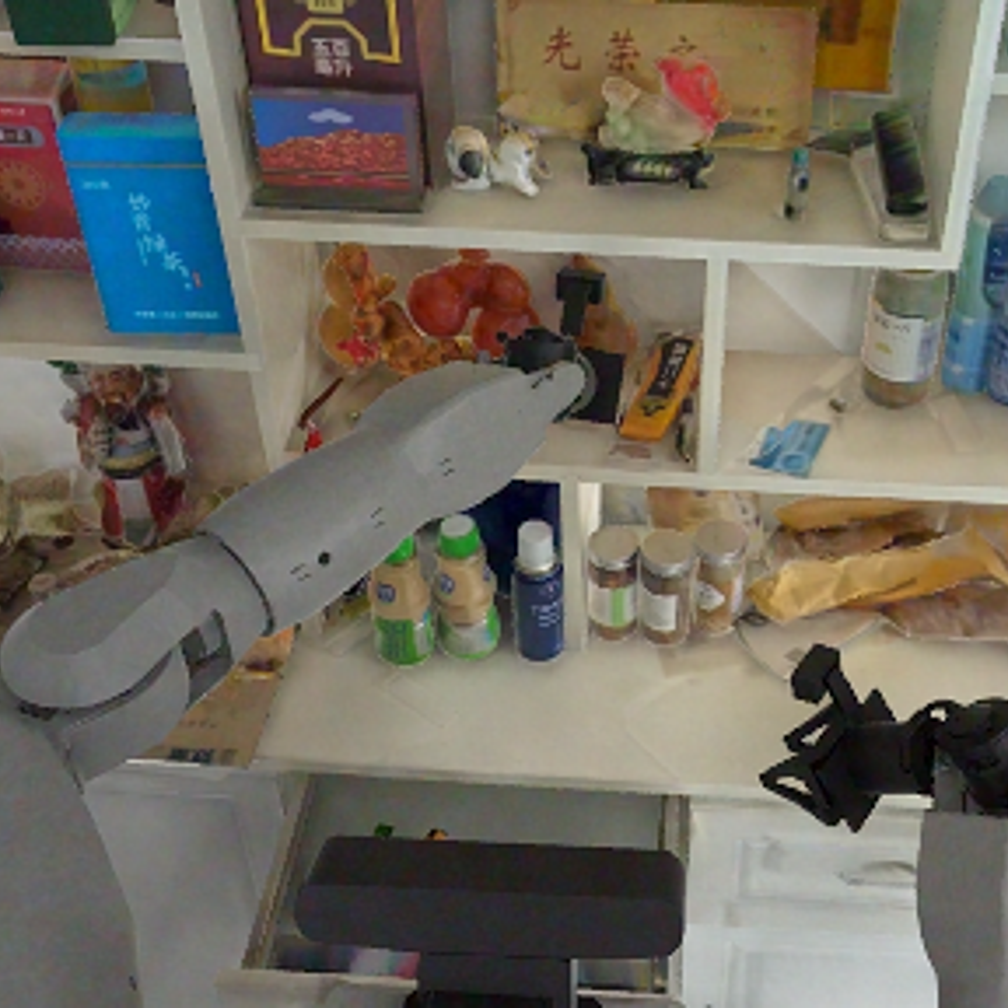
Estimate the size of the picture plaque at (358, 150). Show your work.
Actual span ≈ 13.7 cm
Edge pixels: (255, 146), (419, 153)
Span in pixels = √((419 − 255)² + (153 − 146)²) = 164 px
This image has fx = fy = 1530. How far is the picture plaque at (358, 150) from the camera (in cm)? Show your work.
Depth = focal length × actual span / span in pixels = 1530 × 13.7 / 164 = 127.8 cm
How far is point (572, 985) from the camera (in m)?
0.701
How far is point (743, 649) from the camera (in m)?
1.619
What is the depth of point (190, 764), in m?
1.508
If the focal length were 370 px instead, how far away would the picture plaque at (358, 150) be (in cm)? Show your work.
Depth = focal length × actual span / span in pixels = 370 × 13.7 / 164 = 30.9 cm
